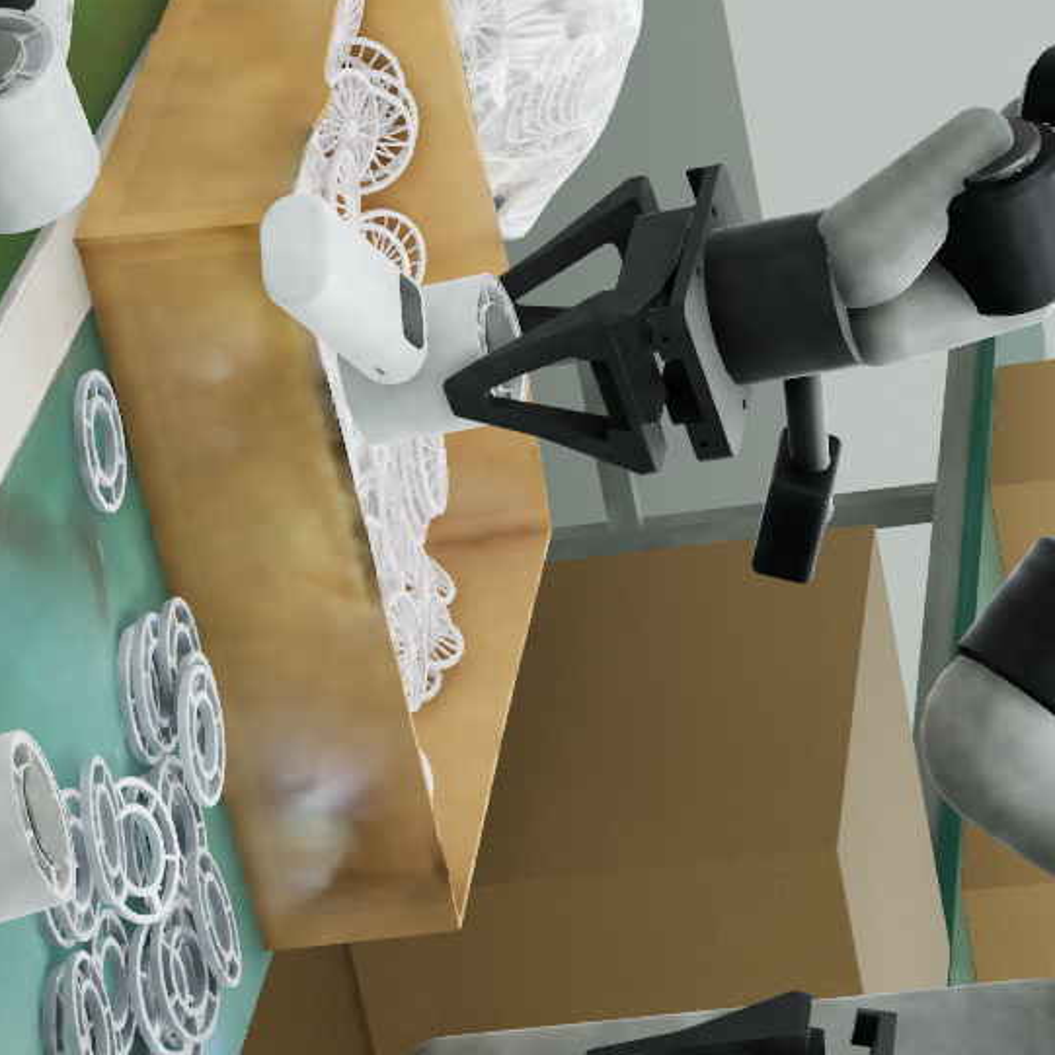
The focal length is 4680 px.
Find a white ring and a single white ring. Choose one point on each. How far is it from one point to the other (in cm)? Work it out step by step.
White ring: at (168, 671), depth ≈ 172.8 cm
Single white ring: at (106, 418), depth ≈ 172.7 cm
Gap in the image plane ≈ 9.6 cm
Depth gap = 172.8 - 172.7 = 0.1 cm
Total distance = √(gap in the image plane² + depth gap²) = √(9.6² + 0.1²) = 9.6 cm
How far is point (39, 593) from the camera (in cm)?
162.8
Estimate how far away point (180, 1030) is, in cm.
166.8
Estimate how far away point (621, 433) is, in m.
1.643
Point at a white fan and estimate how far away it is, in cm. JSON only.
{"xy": [334, 297], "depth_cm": 158.7}
